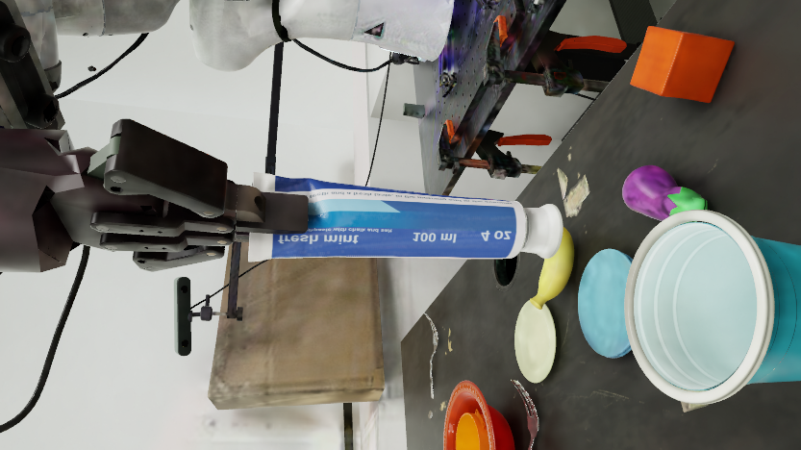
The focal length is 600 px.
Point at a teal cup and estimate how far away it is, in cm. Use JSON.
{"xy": [779, 299], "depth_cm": 27.8}
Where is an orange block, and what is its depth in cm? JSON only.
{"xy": [675, 72], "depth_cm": 45.5}
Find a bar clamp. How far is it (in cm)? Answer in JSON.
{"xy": [512, 168], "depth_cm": 96.2}
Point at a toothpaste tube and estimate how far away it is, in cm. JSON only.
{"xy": [486, 230], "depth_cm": 33.2}
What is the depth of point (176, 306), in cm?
133.5
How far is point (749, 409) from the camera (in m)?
0.41
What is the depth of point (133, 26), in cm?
81.7
